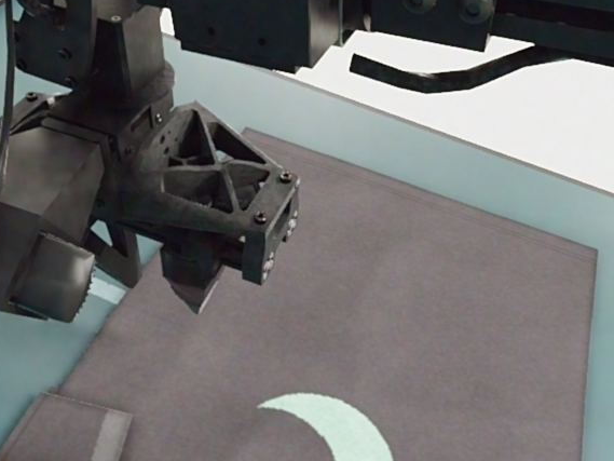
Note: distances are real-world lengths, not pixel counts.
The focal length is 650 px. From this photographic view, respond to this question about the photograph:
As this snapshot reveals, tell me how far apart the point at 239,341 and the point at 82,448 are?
4.55 inches

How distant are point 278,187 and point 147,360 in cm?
17.8

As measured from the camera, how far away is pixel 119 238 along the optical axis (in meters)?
0.37

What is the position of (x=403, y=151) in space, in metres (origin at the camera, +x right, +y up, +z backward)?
(0.087, 0.071, -0.585)

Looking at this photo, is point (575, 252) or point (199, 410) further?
point (575, 252)

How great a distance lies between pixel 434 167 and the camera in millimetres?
576

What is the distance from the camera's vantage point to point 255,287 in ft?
1.51

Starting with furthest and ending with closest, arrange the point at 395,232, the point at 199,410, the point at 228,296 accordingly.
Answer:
the point at 395,232
the point at 228,296
the point at 199,410

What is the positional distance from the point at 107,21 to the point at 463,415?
31.6 centimetres

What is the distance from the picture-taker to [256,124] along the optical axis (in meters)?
0.58

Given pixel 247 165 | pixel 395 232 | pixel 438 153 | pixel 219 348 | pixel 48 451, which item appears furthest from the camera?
pixel 438 153

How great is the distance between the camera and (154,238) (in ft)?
1.02

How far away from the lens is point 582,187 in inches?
22.99

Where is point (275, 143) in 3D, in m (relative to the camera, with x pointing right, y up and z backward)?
(-0.027, 0.076, -0.564)

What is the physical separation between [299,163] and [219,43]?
14.39 inches

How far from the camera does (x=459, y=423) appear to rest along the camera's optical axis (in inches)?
16.22

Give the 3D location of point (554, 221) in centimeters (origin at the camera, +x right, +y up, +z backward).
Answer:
(20.9, 0.7, -55.1)

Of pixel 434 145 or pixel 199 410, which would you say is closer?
pixel 199 410

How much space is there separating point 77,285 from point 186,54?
47.6 cm

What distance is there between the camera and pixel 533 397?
0.43m

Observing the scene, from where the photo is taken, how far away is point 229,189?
284 millimetres

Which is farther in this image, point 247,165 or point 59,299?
point 247,165

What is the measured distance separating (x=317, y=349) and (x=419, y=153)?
23.2 cm
